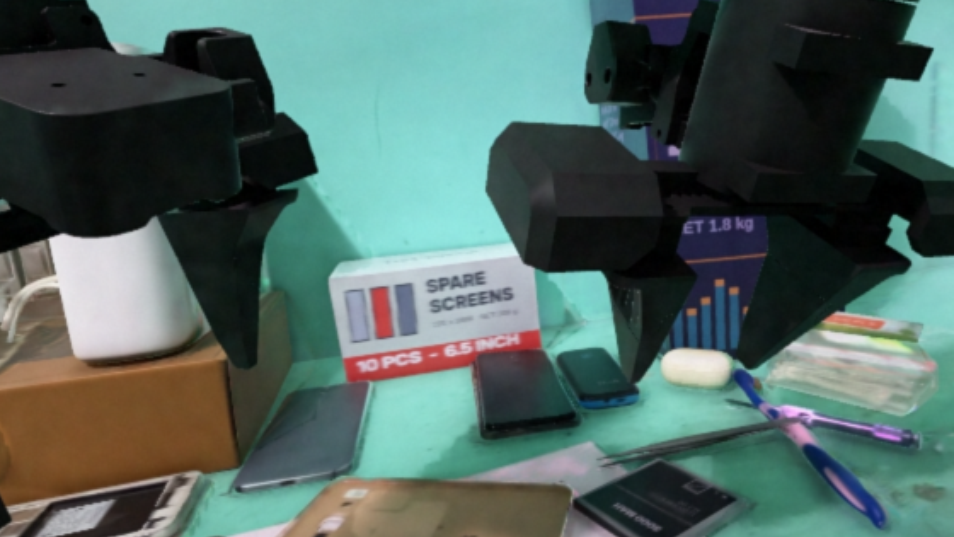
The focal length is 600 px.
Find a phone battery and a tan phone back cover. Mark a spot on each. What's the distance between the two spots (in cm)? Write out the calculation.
Phone battery: pixel (653, 505), depth ~ 32.1 cm
Tan phone back cover: pixel (455, 529), depth ~ 32.2 cm
Offset in the image plane ~ 10.7 cm
Depth offset = 32.2 - 32.1 = 0.1 cm
Total distance = sqrt(offset in the image plane**2 + depth offset**2) = sqrt(10.7**2 + 0.1**2) = 10.7 cm
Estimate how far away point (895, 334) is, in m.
0.444
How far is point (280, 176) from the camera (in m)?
0.240
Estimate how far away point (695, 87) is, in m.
0.216
